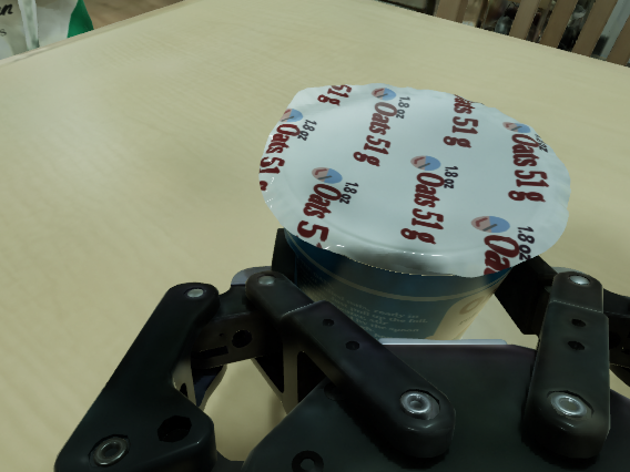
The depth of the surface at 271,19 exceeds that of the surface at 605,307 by 39.2 centimeters.
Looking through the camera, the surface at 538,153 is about 13.7 centimeters away.
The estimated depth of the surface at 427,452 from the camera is 6.7 centimeters.
